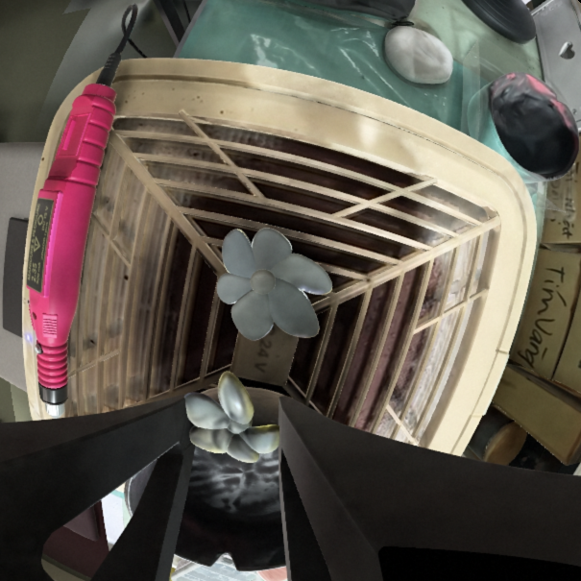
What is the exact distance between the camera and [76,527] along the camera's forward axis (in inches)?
23.46

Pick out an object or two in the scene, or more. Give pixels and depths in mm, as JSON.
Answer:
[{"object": "cardboard box", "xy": [554, 326], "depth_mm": 164}, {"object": "large grey flower", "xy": [267, 273], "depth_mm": 94}, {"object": "pink electric rotary drill", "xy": [56, 279], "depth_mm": 80}]

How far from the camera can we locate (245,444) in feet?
0.23

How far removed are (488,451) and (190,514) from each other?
0.724ft

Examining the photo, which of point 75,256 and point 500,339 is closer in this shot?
point 75,256

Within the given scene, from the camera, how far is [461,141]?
3.97 inches

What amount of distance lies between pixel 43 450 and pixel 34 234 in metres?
0.09

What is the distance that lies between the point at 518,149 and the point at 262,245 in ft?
0.74

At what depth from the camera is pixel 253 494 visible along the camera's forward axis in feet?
0.36

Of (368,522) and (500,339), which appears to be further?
(500,339)

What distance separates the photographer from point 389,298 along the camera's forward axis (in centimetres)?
11.8

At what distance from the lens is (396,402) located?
126 millimetres

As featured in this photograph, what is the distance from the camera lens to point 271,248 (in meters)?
0.10

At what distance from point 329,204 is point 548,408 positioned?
0.663 ft

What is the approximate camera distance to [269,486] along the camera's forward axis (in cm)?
11.1

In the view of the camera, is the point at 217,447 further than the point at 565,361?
No

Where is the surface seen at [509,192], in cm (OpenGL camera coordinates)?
(10.2, 4.6, -10.7)

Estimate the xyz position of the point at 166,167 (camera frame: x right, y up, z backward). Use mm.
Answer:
(-48, 49, -104)
